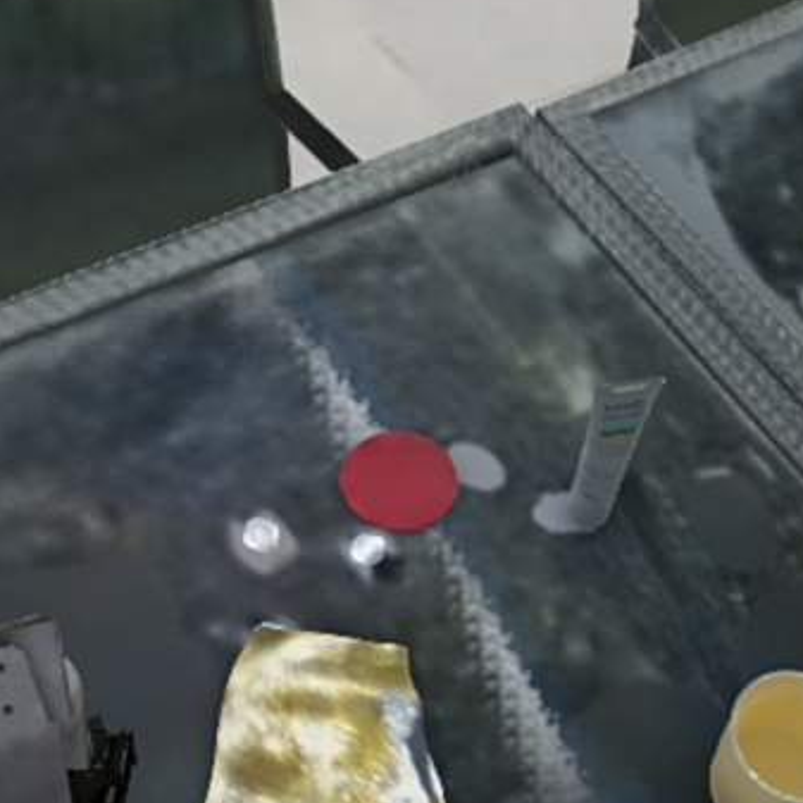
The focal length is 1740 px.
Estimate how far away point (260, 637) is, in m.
1.21
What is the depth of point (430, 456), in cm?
134.6
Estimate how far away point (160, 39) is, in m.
1.61
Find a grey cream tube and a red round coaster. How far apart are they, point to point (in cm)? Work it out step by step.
Grey cream tube: at (594, 477), depth ≈ 128.5 cm
Red round coaster: at (399, 461), depth ≈ 133.8 cm
Gap in the image plane ≈ 15.0 cm
Depth gap = 133.8 − 128.5 = 5.3 cm
Distance = √(gap in the image plane² + depth gap²) = √(15.0² + 5.3²) = 15.9 cm
